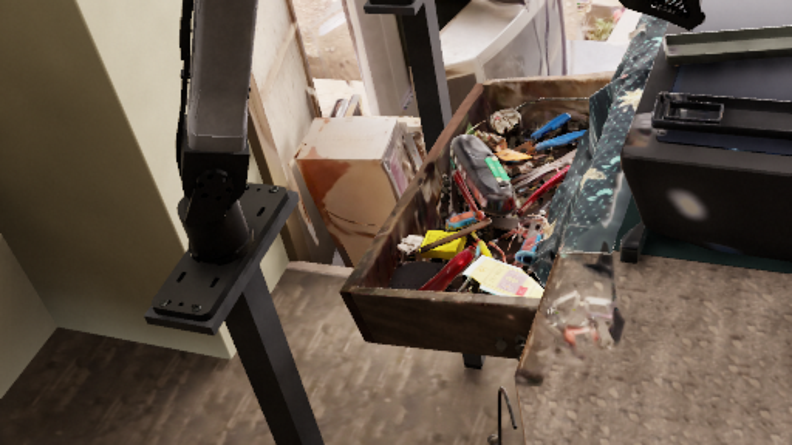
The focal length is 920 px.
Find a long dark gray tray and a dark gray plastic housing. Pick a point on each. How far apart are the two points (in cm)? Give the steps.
Long dark gray tray: at (761, 116), depth ~ 86.7 cm
Dark gray plastic housing: at (464, 155), depth ~ 123.9 cm
Offset in the image plane ~ 25.2 cm
Depth offset = 123.9 - 86.7 = 37.2 cm
Distance = sqrt(offset in the image plane**2 + depth offset**2) = sqrt(25.2**2 + 37.2**2) = 44.9 cm
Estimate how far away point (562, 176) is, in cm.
120.4
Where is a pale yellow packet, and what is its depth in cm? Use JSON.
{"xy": [503, 277], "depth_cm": 105.8}
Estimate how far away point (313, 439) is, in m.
1.210
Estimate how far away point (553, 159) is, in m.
1.319
